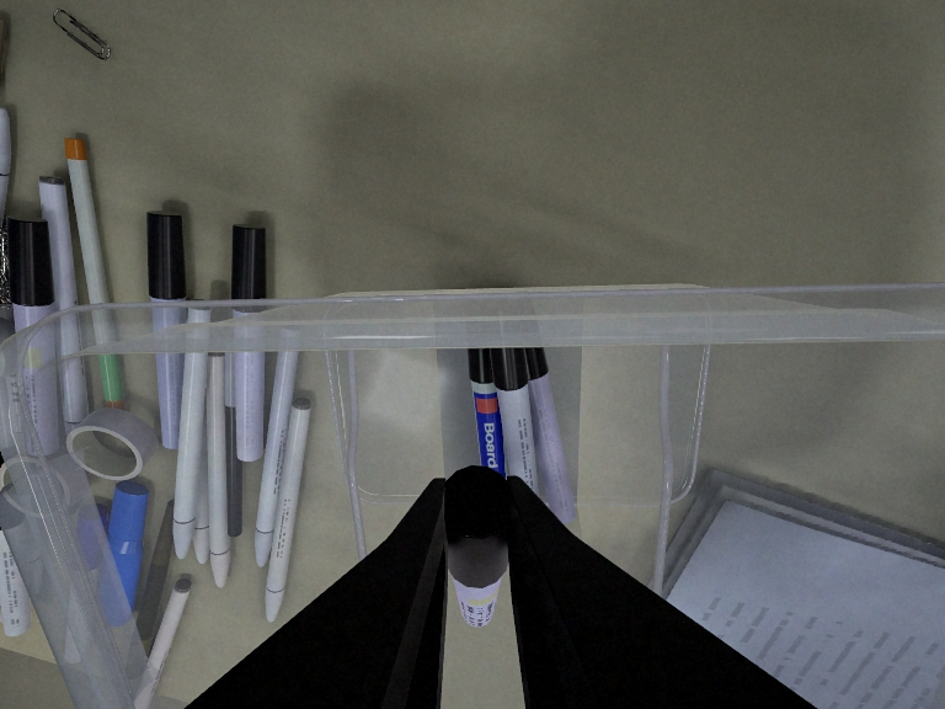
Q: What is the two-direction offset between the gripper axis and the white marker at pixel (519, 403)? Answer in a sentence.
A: Aligning the claw with the white marker at pixel (519, 403) in the gripper's own frame takes 2.6 cm to the right and 4.9 cm down.
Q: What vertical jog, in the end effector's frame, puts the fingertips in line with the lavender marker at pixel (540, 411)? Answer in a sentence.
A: The up/down move of the end effector in its own frame that lines it up with the lavender marker at pixel (540, 411) is 5.8 cm down.
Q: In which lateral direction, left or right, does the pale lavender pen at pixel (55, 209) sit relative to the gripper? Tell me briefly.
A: Left, no doubt.
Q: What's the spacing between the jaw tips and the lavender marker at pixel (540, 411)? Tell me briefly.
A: Close to 15.3 cm.
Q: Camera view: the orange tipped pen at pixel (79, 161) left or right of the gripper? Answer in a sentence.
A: It's left for the orange tipped pen at pixel (79, 161).
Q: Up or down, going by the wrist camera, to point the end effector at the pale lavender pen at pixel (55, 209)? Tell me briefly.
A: In the picture, up.
